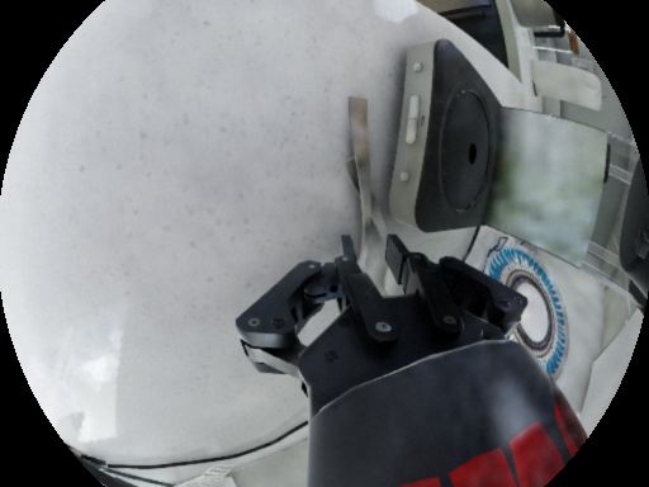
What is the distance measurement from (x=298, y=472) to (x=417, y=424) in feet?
1.556

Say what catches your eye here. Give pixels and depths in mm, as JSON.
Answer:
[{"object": "silver utensil", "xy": [355, 104], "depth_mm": 133}]

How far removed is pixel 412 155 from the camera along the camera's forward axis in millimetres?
149

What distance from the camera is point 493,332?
0.067 meters

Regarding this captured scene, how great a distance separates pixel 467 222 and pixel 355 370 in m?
0.225

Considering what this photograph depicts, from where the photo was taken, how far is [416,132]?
0.142 m

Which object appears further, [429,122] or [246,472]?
[246,472]

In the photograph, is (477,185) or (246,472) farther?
(246,472)

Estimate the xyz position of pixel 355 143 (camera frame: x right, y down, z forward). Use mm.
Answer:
(21, -68, 142)

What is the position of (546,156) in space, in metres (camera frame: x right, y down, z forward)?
(0.258, -0.101, 0.156)

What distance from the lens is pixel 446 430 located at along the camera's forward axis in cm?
2.3

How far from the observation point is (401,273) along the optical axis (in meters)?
0.135

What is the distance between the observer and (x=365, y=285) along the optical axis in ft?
0.302

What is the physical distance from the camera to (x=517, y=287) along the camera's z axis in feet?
1.426

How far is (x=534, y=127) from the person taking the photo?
161mm

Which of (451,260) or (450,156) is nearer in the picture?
(451,260)

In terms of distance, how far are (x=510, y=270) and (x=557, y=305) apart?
26.2cm

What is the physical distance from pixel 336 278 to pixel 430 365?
8.4 centimetres
